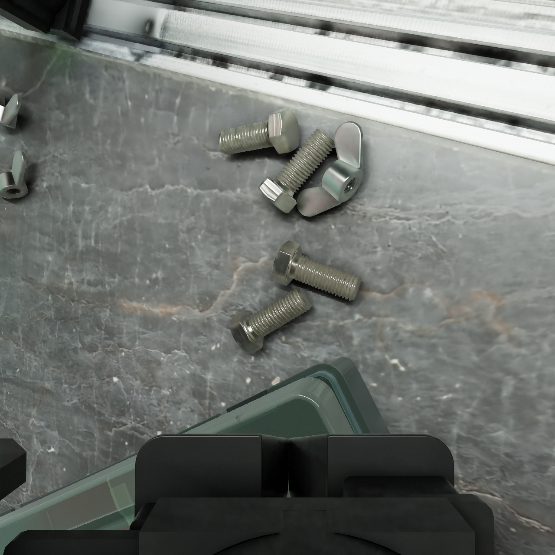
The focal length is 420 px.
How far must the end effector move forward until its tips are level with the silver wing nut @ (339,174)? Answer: 4.8 cm
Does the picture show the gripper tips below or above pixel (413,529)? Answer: above
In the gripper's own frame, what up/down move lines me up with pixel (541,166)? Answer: 12.2 cm up
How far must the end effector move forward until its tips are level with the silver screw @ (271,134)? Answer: 5.9 cm
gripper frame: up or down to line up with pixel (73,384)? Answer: down
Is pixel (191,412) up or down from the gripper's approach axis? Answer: down
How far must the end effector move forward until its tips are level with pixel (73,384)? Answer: 16.3 cm
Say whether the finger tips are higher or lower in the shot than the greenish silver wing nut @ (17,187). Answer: lower
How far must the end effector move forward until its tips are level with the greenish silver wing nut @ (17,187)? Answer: 16.2 cm
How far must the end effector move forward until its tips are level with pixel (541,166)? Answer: 3.0 cm
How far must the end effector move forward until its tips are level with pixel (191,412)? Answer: 11.8 cm
